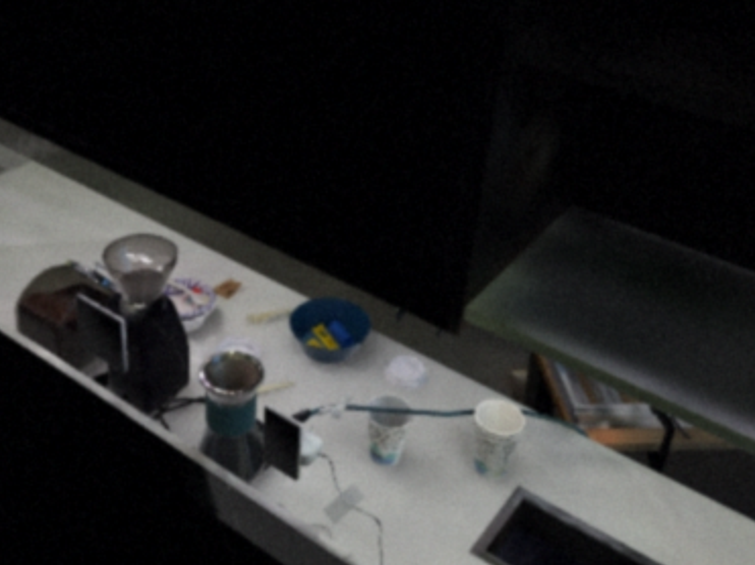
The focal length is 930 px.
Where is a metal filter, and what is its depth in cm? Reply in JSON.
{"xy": [249, 372], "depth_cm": 163.1}
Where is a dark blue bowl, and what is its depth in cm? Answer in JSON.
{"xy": [340, 307], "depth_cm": 208.0}
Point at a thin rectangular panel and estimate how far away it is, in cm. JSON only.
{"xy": [94, 338], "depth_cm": 165.9}
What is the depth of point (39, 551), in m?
2.195
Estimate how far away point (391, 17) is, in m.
1.020
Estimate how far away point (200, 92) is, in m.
1.256
